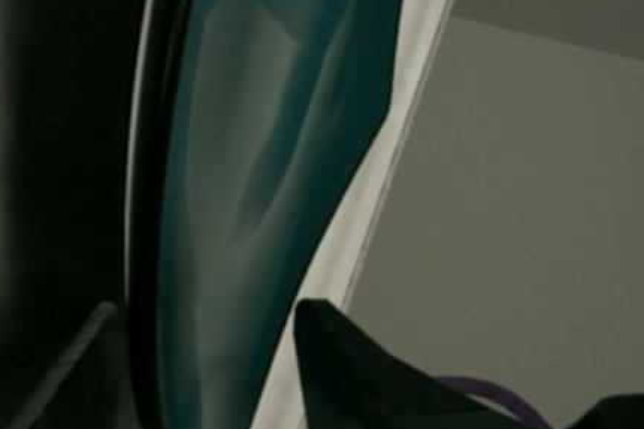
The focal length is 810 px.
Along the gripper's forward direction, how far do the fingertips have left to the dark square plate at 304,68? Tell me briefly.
Around 82mm forward.
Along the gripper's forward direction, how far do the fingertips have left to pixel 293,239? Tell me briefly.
Around 69mm forward.
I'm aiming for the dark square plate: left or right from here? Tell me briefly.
Right, I think.
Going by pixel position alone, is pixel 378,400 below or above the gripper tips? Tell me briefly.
In the image, pixel 378,400 is below the gripper tips.
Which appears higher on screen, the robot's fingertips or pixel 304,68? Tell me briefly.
Pixel 304,68 is higher in the picture.
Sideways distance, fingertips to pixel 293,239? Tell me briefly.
About 26mm right.
